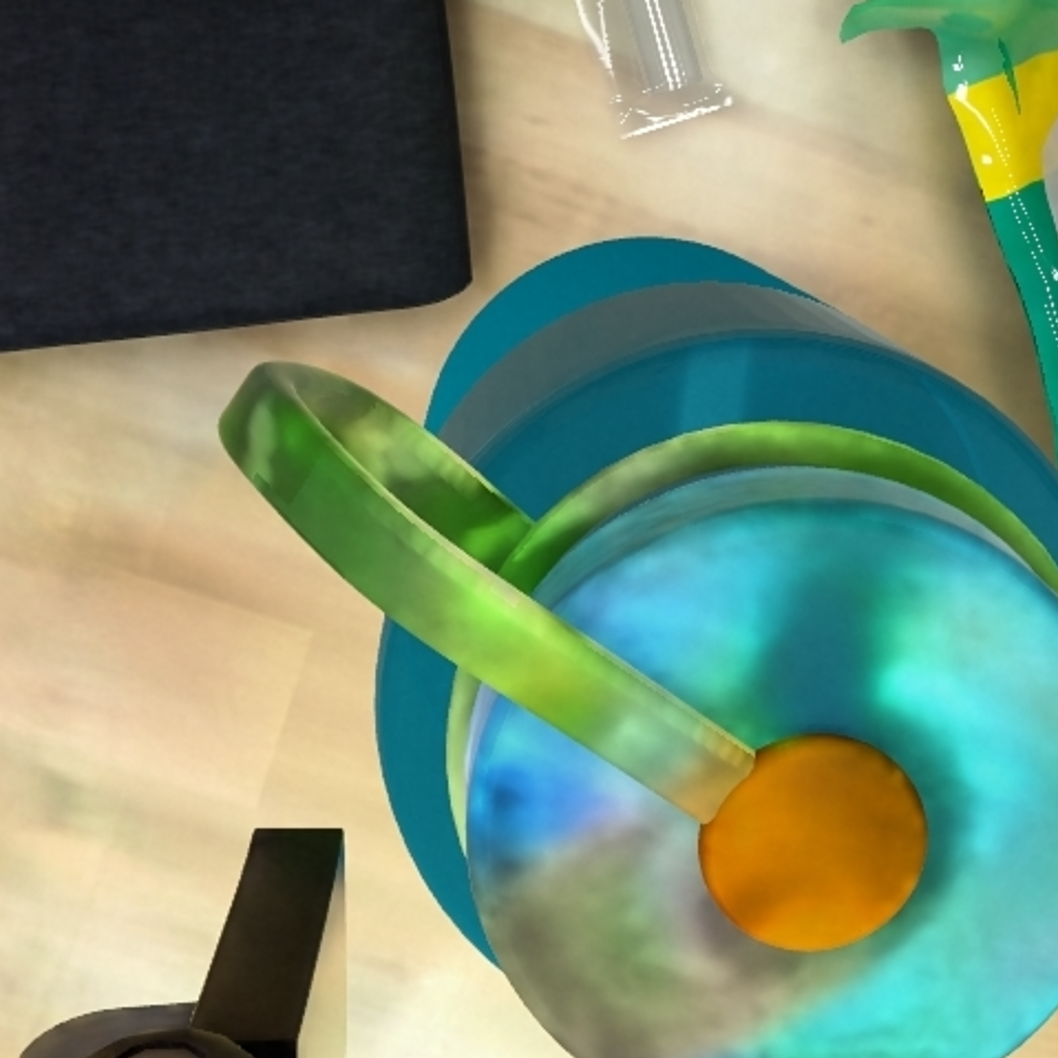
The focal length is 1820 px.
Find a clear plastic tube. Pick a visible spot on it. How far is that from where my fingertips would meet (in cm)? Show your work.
Where the fingertips would meet: at (820, 884), depth ~ 17.1 cm
Clear plastic tube: at (668, 49), depth ~ 34.9 cm
Forward = object depth - fingertip depth = 34.9 - 17.1 = 17.8 cm
Right of the fingertips ~ -0.5 cm
Down from the fingertips ~ -13.6 cm
Total distance = sqrt(forward**2 + right**2 + down**2) = sqrt(17.8**2 + (-0.5)**2 + (-13.6)**2) = 22.4 cm
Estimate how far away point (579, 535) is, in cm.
19.9
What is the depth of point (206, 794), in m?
0.400
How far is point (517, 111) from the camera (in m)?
0.363
